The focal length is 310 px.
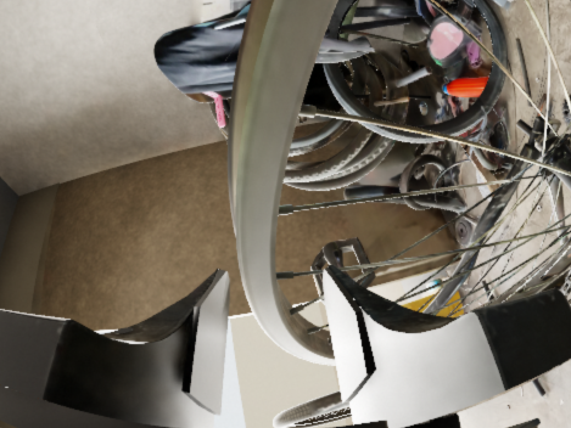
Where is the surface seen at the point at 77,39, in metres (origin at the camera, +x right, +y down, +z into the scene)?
(-0.966, -0.814, 1.037)

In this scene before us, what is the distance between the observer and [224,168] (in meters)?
1.690

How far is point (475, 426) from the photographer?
3.980 feet

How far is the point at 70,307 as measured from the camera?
132.4 centimetres

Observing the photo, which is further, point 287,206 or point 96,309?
point 96,309

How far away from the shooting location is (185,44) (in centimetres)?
72.4

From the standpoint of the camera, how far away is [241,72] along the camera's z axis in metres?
0.092

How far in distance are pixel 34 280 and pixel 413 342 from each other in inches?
77.76

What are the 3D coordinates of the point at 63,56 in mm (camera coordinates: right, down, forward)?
(-1070, -763, 1078)

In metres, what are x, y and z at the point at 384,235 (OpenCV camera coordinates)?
(0.480, 0.105, 1.443)

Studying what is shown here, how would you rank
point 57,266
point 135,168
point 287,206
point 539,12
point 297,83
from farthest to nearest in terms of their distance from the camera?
point 135,168 > point 57,266 > point 539,12 > point 287,206 > point 297,83

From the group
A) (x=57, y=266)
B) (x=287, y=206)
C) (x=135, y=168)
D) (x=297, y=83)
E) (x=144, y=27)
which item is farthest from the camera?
(x=135, y=168)

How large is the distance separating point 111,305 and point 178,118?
1070 mm

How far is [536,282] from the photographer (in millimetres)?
364

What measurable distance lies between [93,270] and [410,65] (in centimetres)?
180.1

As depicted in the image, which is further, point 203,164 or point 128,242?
point 203,164

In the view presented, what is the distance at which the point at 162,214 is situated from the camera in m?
1.569

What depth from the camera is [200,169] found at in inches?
66.85

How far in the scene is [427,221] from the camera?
1461mm

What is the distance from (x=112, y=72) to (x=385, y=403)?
1650 millimetres

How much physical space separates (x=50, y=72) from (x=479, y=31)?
6.296 ft

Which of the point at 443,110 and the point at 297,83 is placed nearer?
the point at 297,83

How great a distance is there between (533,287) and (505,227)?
787mm
